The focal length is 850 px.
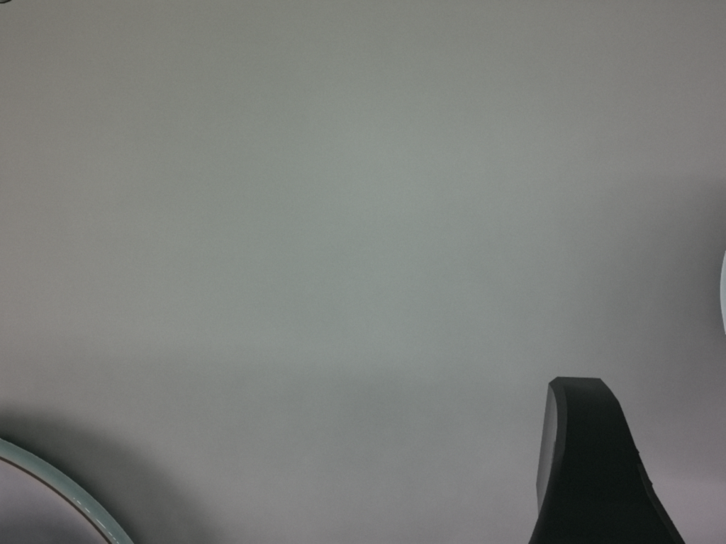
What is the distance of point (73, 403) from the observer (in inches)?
10.50

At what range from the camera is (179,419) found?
0.27 meters

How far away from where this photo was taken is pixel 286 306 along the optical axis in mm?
264

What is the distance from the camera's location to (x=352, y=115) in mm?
263

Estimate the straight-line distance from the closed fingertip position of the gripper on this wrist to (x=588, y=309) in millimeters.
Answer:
141

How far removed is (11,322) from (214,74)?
0.10 meters

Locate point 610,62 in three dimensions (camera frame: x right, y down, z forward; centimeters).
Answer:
(7.5, -6.4, 26.0)

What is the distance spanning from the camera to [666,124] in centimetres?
26.0

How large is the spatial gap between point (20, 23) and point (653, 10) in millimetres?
196

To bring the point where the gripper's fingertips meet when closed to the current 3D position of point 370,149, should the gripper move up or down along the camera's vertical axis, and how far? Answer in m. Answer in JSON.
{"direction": "up", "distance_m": 0.061}

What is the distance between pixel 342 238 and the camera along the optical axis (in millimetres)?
263

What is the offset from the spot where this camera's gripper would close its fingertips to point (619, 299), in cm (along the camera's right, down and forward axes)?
(3.0, -1.5, 13.8)

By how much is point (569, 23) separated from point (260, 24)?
0.10m

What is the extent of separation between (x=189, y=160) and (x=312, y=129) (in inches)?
1.55

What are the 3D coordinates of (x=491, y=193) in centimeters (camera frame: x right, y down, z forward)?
(3.9, -2.4, 26.2)

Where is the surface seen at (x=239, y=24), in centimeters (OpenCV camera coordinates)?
(-3.8, -7.7, 26.5)

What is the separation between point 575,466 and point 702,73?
0.20 meters

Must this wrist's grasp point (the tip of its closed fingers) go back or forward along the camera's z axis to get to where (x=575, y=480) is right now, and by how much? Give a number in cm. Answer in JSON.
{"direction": "back", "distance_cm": 3.3}

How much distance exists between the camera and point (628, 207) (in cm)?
26.0

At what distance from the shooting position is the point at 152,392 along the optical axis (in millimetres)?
266

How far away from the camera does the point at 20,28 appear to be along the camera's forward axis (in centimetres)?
26.8

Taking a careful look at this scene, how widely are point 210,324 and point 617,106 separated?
0.14 metres
